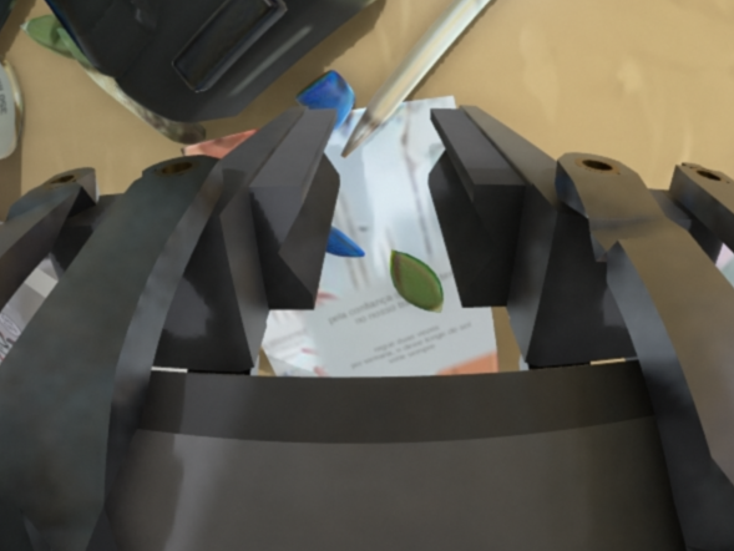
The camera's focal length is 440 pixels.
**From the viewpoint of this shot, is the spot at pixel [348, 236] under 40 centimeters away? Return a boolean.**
true

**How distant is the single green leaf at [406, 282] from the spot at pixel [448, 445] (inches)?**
It's about 5.7 inches.

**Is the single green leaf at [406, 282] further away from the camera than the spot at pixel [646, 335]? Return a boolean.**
true

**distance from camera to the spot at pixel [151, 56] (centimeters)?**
Depth: 9.9 centimeters.

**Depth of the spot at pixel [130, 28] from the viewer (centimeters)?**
The camera is 9.3 centimeters from the spot at pixel [130, 28].

